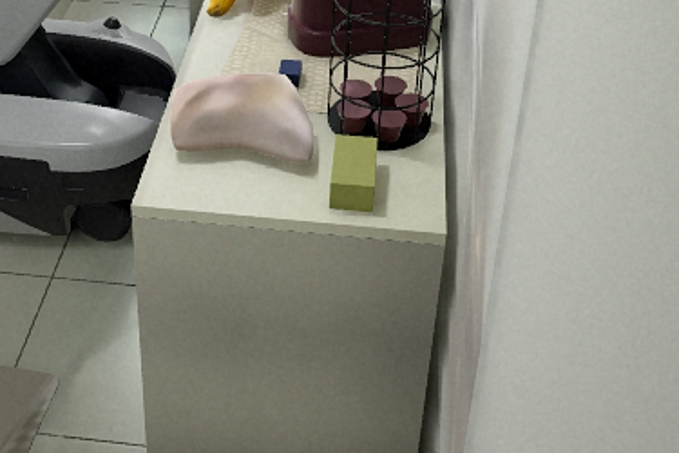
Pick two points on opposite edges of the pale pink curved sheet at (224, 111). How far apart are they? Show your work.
Physical size ≈ 19.9 cm
Endpoints: (172, 105), (311, 121)
Size in pixels = √((311 − 172)² + (121 − 105)²) = 140 px
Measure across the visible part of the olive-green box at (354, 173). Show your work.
Physical size ≈ 5.5 cm
Endpoints: (331, 171), (374, 175)
Size in pixels = √((374 − 331)² + (175 − 171)²) = 43 px
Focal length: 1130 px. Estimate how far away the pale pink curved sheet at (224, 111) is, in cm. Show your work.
Depth = focal length × physical size / size in pixels = 1130 × 19.9 / 140 = 160.6 cm
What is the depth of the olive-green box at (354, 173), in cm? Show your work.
Depth = focal length × physical size / size in pixels = 1130 × 5.5 / 43 = 144.5 cm
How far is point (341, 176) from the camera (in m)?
1.432
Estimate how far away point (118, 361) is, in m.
2.478
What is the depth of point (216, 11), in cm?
186.2
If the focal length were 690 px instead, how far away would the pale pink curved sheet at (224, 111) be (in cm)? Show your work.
Depth = focal length × physical size / size in pixels = 690 × 19.9 / 140 = 98.1 cm
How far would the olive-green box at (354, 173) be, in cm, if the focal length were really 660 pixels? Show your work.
Depth = focal length × physical size / size in pixels = 660 × 5.5 / 43 = 84.4 cm
